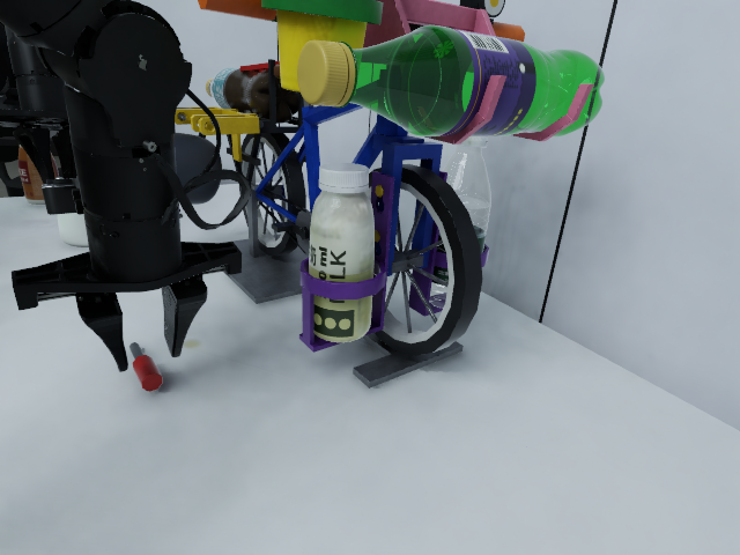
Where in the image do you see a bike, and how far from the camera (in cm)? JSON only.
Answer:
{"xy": [431, 199], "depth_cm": 37.3}

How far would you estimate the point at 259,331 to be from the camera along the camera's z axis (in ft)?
1.613

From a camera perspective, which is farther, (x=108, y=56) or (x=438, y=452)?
(x=438, y=452)

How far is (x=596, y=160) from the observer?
46.1 centimetres

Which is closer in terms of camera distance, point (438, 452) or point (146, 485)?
point (146, 485)

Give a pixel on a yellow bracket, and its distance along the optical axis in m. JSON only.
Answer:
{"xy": [235, 126], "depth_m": 0.520}

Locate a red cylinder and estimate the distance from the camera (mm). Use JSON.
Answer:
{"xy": [145, 375], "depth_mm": 379}

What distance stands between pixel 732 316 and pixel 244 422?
0.411 metres

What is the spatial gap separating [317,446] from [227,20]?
96.5 centimetres

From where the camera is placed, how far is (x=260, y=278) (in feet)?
1.959

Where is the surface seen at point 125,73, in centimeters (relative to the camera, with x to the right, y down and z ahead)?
(-12.7, -10.6, 23.9)

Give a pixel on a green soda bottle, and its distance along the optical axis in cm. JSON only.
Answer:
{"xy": [419, 64], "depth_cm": 24.6}

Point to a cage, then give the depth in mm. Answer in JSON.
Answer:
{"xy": [347, 291], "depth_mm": 365}

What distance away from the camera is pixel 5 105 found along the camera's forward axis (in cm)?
64.2

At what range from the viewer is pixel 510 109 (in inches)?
11.34

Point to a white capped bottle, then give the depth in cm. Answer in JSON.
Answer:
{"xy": [333, 253], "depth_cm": 36.2}

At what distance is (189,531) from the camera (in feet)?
0.903

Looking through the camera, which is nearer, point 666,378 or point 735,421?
point 735,421

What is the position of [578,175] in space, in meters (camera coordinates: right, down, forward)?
(0.217, -0.107, 0.479)

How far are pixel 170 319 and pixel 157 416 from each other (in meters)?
0.077

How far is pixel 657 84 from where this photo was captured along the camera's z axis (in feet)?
1.323

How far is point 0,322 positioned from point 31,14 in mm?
387

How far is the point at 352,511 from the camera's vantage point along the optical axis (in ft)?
0.967
